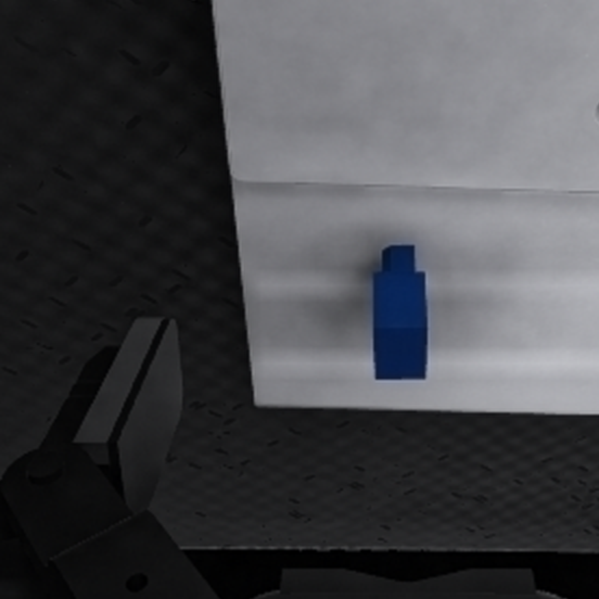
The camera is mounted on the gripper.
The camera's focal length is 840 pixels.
Operator: Give me the depth of pixel column 74, row 307.
Robot: 245 mm
Operator: Could you estimate how far pixel column 126, row 159 is from the camera?
Robot: 197 mm
Operator: Pixel column 300, row 402 — depth?
Robot: 268 mm
Operator: How big is the depth gap between pixel column 480, row 387 and pixel column 24, row 7?
Robot: 91 mm
Operator: Report the depth value at pixel column 595, row 196.
Robot: 188 mm
Operator: i need the depth for pixel column 120, row 452
Robot: 136 mm
